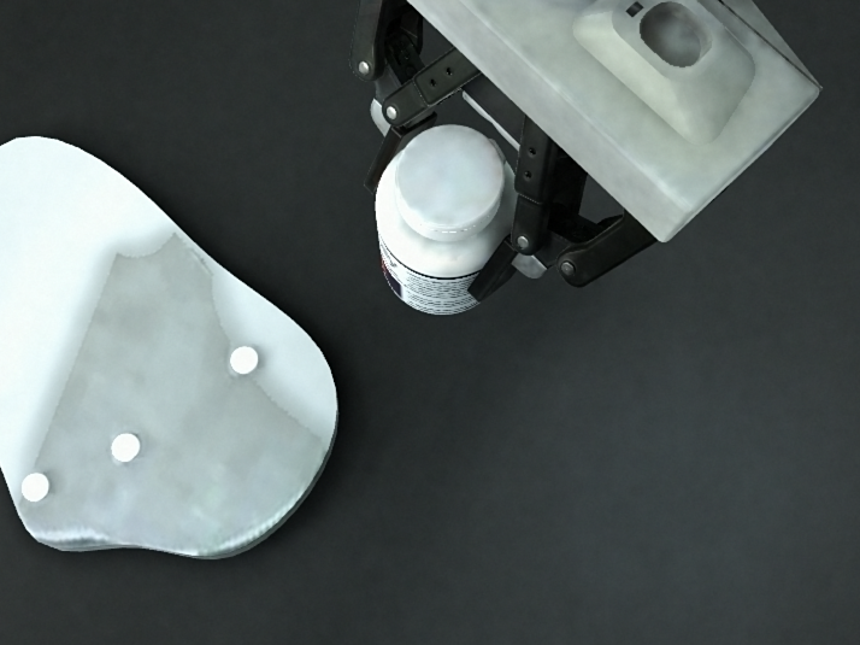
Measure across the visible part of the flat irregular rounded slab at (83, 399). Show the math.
Actual span ≈ 15.3 cm
Opposite edges: (8, 488), (208, 254)
Span in the image = √((208 - 8)² + (488 - 254)²) = 308 px
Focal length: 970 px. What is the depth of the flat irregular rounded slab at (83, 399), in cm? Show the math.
Depth = focal length · actual span / span in the image = 970 · 15.3 / 308 = 48.2 cm
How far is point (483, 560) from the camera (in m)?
0.453
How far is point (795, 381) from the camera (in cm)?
46.5
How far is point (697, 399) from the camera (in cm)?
46.7
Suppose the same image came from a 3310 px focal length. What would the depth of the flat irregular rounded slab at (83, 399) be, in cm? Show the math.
Depth = focal length · actual span / span in the image = 3310 · 15.3 / 308 = 164.4 cm
